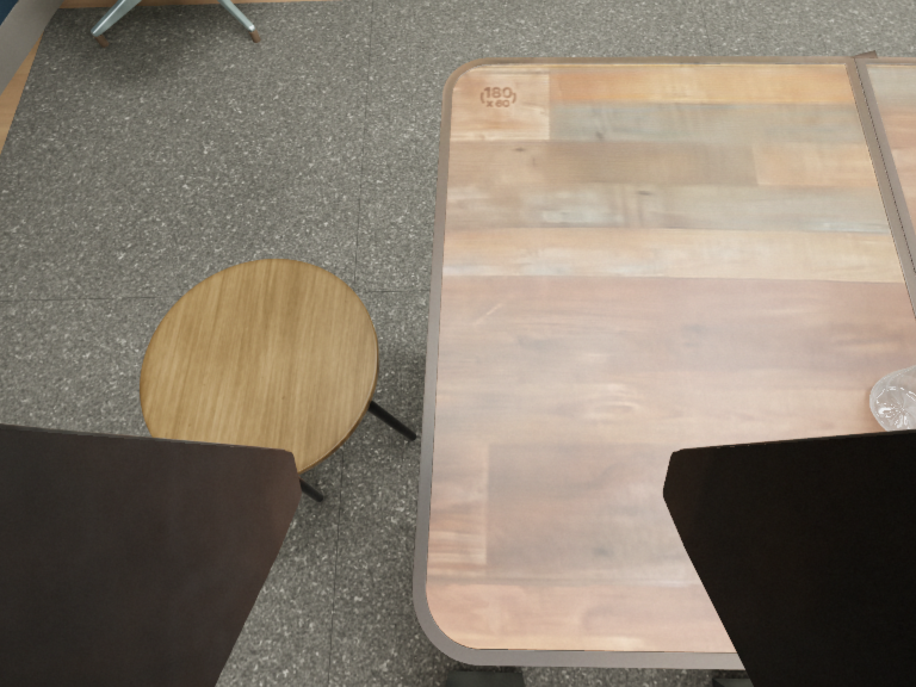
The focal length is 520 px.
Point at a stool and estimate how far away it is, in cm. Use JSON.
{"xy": [276, 338], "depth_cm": 75.1}
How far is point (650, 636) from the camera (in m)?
0.391
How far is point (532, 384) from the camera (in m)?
0.458
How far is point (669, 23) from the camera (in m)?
1.546
